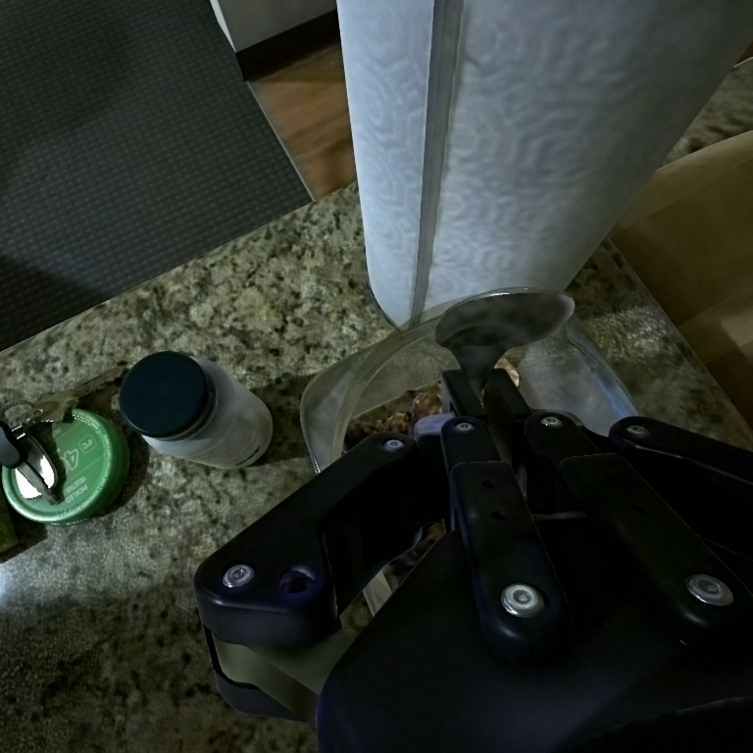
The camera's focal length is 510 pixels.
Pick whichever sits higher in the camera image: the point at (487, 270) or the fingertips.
the point at (487, 270)
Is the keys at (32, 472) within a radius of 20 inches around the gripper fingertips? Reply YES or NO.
YES
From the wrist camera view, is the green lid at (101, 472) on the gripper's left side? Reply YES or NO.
YES
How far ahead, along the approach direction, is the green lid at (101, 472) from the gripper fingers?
about 112 millimeters
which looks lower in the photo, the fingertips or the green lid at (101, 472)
the green lid at (101, 472)
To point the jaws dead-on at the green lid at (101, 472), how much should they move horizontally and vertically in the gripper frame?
left by 196 millimeters; down by 102 millimeters
